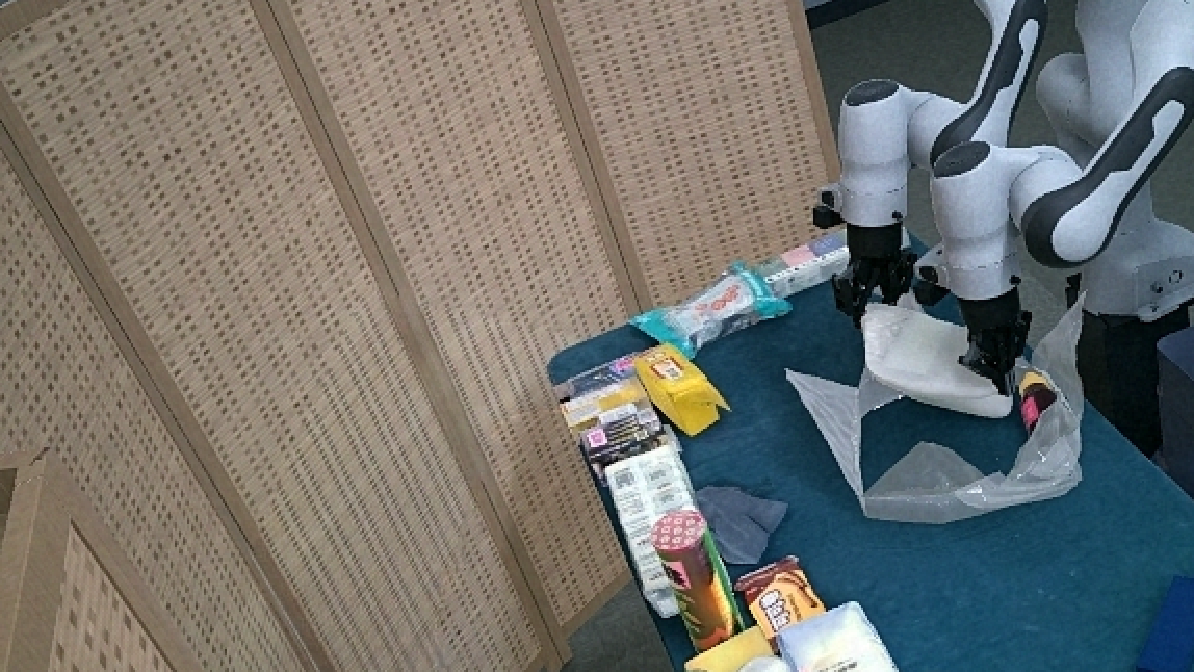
The longest side of the yellow snack bag @ (672, 388) is approximately 0.16 m.
Relative to the camera, the translucent plastic bag @ (955, 487) sits at a depth of 1.96 m.
The image puts the yellow snack bag @ (672, 388) at a depth of 2.28 m.
